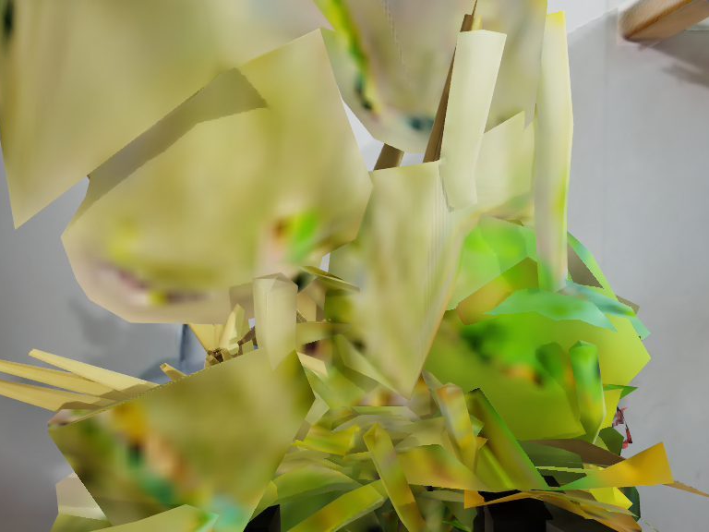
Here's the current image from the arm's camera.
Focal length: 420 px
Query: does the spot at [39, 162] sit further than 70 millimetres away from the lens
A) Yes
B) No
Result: B
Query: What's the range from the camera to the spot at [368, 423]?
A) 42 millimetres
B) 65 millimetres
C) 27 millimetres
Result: B
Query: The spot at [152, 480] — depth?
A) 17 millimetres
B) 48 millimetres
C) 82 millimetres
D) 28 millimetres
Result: B
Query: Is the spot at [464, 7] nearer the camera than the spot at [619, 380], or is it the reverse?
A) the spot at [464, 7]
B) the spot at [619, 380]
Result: A
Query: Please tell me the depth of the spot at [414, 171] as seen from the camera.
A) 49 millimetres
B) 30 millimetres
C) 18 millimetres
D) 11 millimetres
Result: A
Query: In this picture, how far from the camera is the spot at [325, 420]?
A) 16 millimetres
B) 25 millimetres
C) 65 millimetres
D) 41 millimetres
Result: C
